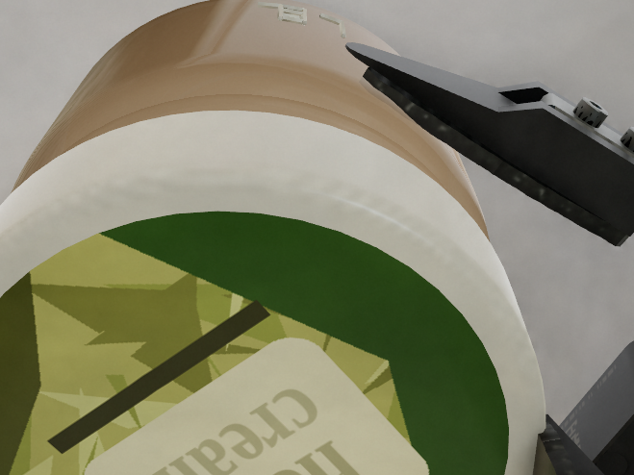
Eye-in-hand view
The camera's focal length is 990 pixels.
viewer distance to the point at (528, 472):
15cm
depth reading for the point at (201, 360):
14cm
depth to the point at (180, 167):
13cm
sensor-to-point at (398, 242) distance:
13cm
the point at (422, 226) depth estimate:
13cm
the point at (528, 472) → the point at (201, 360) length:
5cm
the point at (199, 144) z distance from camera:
13cm
